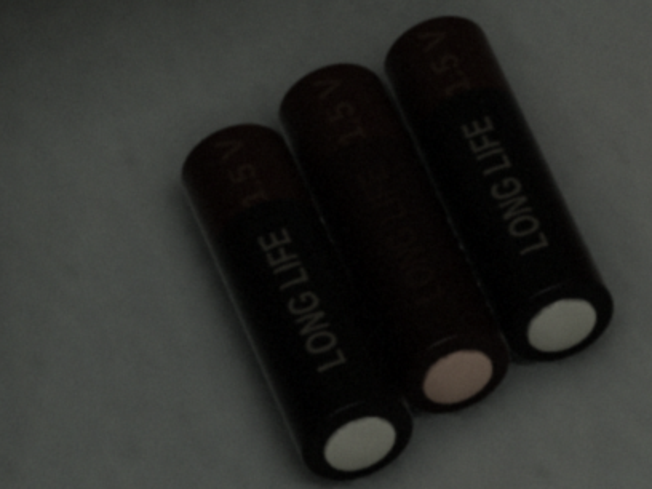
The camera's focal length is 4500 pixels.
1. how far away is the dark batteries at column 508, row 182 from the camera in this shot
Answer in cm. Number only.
55.0
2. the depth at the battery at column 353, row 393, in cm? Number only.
52.7
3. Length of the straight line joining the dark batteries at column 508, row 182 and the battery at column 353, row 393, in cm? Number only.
3.9
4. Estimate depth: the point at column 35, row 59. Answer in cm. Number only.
58.7
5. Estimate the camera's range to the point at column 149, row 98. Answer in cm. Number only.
58.1
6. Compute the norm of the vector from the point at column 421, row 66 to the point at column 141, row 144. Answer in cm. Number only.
3.8
